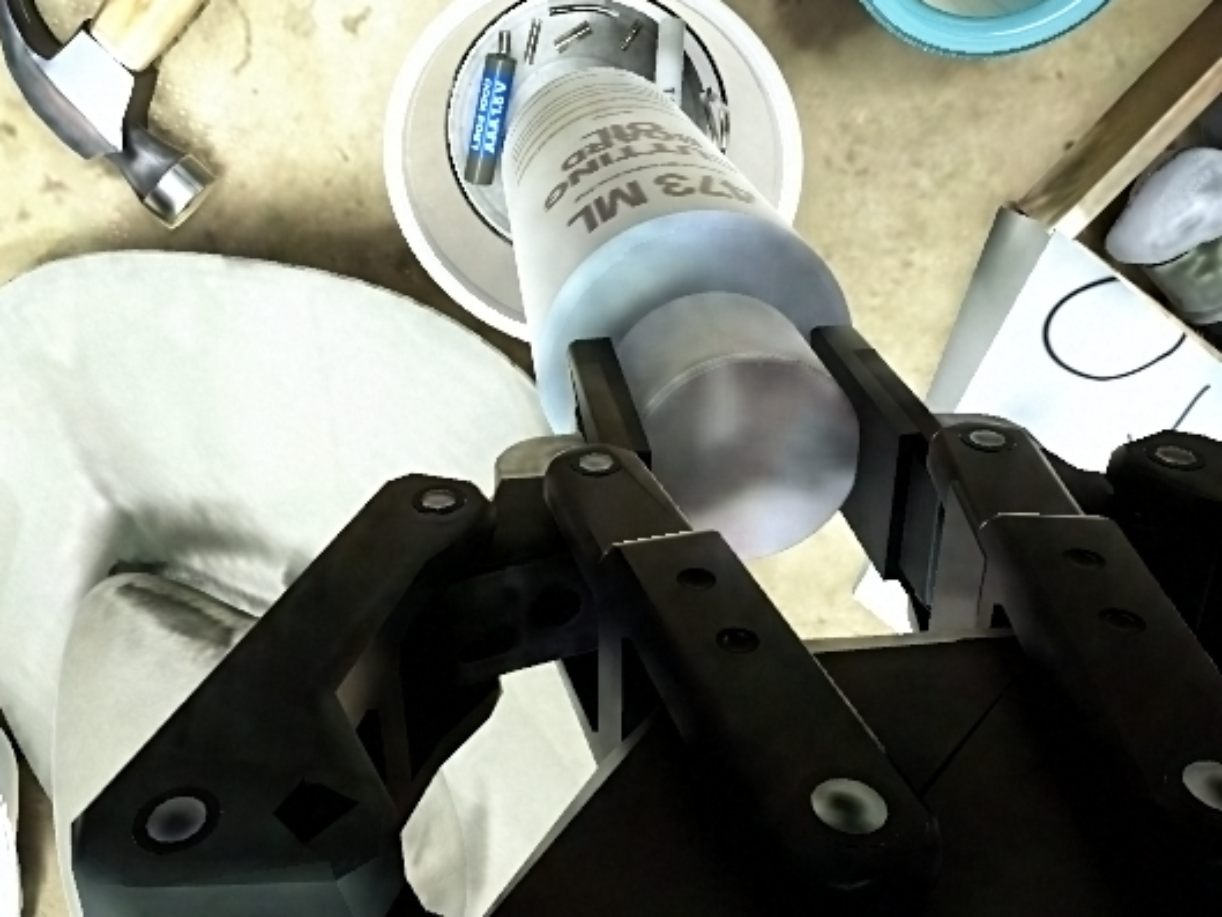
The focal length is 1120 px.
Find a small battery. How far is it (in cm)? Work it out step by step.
Location: (490, 128)
Opposite edges: (477, 184), (502, 53)
Size in the image = sqrt((502 - 477)^2 + (184 - 53)^2) = 133 px
Actual size: about 4.4 cm
Depth = focal length * actual size / size in the image = 1120 * 4.4 / 133 = 37.1 cm
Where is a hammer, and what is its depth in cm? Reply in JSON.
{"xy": [102, 68], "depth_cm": 37.3}
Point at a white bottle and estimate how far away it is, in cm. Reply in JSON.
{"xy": [622, 234], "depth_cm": 17.2}
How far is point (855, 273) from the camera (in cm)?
39.4
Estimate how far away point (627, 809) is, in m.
0.086
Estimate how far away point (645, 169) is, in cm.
19.6
